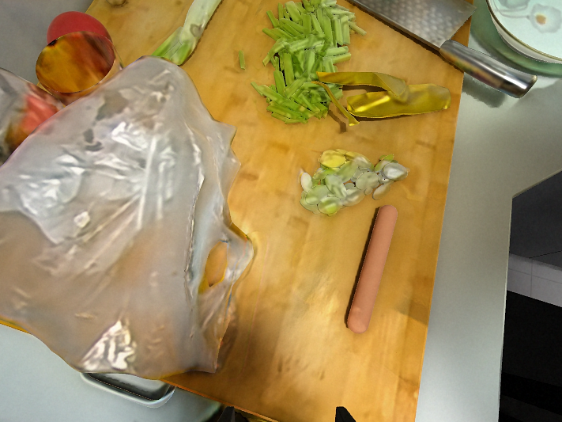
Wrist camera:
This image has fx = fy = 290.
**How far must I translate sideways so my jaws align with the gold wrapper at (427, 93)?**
17.5 centimetres right, approximately.

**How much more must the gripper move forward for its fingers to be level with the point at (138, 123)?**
Approx. 15.4 centimetres.

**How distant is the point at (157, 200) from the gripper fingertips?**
Approximately 16.0 centimetres.

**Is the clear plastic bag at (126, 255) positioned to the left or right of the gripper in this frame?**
Looks like left.

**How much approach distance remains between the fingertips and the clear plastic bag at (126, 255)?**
11.5 centimetres.

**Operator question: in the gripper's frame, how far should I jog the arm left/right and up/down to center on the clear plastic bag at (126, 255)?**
You'd move 11.3 centimetres left and 2.0 centimetres up.

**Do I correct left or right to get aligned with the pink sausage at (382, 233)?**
Right for the pink sausage at (382, 233).

